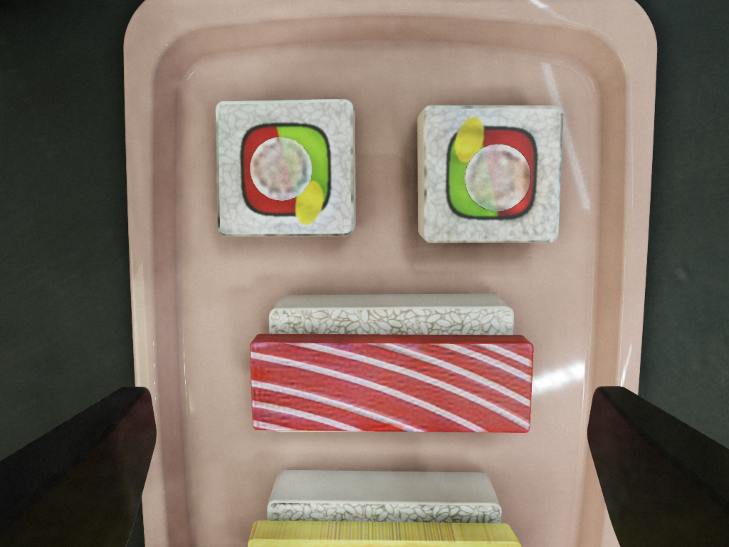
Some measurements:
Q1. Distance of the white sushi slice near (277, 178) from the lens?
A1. around 17.3 cm

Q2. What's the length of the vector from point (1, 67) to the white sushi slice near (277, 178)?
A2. around 9.6 cm

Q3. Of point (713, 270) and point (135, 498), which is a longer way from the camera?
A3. point (713, 270)

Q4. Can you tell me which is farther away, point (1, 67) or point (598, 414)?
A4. point (1, 67)

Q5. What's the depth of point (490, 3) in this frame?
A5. around 17.8 cm

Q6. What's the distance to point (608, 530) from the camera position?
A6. around 20.0 cm

